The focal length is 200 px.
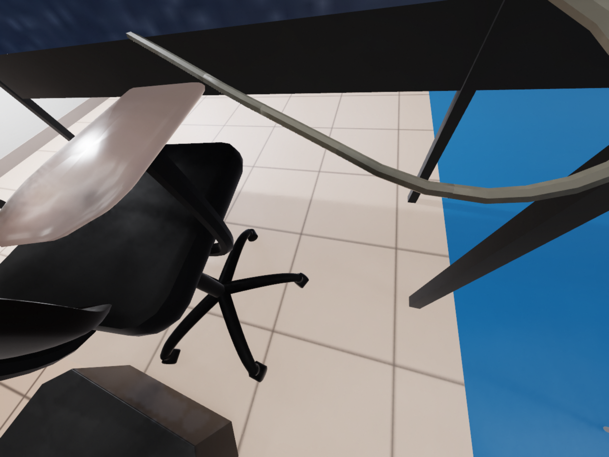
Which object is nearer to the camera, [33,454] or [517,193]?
[517,193]

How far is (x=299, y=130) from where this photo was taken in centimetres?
7.6

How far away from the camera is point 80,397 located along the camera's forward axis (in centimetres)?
57.7

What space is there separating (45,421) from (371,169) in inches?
41.44

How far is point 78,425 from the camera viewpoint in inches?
21.38

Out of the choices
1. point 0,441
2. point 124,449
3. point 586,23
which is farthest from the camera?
point 0,441

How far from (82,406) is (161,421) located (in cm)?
24.9

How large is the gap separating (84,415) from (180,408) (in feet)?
0.771

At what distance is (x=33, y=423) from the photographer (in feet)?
1.833

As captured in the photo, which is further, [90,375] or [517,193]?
[90,375]

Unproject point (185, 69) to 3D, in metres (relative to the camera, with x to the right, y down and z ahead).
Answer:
(-0.058, -0.077, 0.097)

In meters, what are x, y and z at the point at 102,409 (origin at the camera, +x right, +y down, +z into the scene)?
(-0.563, 0.502, 0.556)

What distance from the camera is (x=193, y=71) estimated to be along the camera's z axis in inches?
3.72

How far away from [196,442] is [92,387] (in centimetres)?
36.6

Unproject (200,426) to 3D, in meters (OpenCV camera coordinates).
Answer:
(-0.300, 0.571, 0.576)

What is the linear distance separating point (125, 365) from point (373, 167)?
1151mm

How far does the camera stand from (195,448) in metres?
0.491

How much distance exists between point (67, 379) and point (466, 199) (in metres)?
1.052

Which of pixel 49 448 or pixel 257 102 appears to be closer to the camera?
pixel 257 102

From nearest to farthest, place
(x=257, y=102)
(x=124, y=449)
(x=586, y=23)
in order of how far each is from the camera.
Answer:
(x=586, y=23) < (x=257, y=102) < (x=124, y=449)

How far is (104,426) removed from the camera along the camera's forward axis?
53.5cm

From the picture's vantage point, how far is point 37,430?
1.802 feet

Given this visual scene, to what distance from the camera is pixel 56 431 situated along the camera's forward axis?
1.782ft
